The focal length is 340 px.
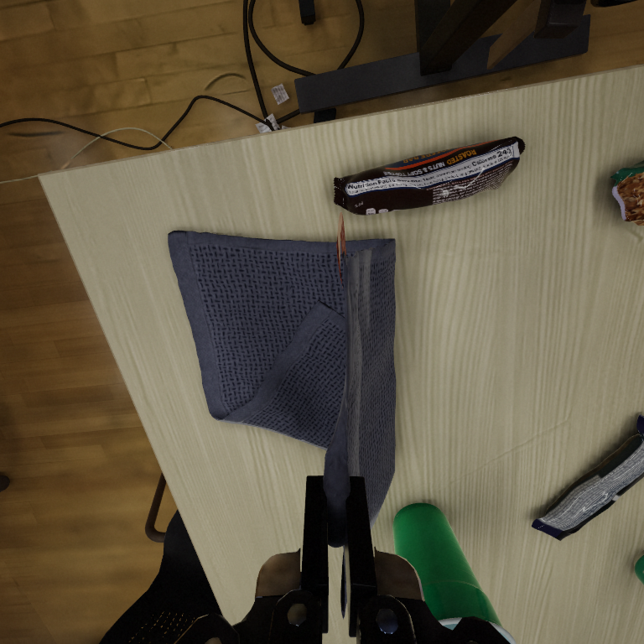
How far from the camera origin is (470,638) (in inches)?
2.94

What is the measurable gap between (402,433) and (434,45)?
0.69 meters

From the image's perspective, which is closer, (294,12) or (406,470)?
(406,470)

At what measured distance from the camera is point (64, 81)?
2.753 feet

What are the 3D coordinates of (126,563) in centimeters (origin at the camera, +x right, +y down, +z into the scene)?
(-81.8, 101.1, 143.7)

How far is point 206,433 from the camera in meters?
0.34

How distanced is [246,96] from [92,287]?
765mm

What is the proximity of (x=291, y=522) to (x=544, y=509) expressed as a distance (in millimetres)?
274

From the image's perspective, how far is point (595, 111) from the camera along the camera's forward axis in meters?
0.24

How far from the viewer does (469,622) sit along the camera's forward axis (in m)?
0.08

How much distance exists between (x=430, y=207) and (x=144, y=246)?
8.85 inches

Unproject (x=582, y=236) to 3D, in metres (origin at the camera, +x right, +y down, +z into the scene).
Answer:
(0.202, -0.066, 0.266)

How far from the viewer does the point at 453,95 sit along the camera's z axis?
0.83m

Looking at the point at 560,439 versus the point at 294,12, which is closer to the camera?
the point at 560,439

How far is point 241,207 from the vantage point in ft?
0.86

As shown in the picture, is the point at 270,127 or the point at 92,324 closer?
the point at 270,127

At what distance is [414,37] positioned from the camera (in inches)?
31.33
